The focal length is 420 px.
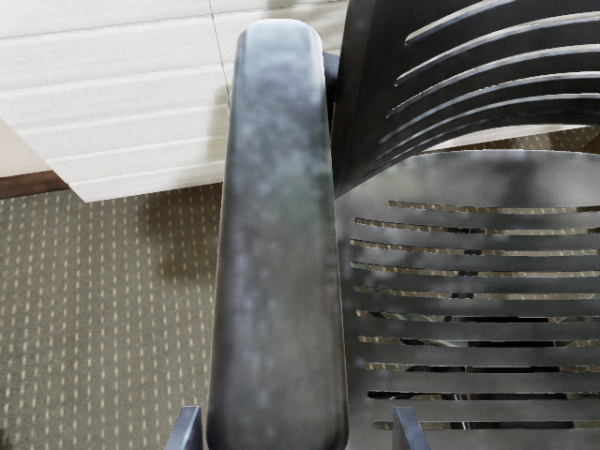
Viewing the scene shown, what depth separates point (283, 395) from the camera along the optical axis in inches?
6.19

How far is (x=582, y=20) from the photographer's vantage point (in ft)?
0.944

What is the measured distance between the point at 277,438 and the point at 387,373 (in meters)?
0.270

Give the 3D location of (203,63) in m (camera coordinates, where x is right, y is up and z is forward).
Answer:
(-0.125, 0.210, 0.545)

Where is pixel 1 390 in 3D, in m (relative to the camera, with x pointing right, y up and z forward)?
(-0.578, -0.320, 0.810)

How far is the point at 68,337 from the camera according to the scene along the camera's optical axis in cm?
85.1

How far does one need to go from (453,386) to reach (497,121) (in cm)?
25.8

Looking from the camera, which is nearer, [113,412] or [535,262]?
[535,262]

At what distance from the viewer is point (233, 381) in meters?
0.160

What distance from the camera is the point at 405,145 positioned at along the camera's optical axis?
0.338 meters

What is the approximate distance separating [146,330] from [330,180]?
0.774 m

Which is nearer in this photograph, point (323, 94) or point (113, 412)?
point (323, 94)

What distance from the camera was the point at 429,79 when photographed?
27.1cm

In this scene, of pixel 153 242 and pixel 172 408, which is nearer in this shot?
pixel 172 408

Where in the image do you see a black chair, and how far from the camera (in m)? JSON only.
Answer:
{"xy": [307, 193], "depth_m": 0.192}

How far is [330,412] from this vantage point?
15.7 centimetres

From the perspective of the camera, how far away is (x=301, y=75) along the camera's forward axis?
22.6cm

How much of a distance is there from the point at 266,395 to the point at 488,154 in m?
0.430
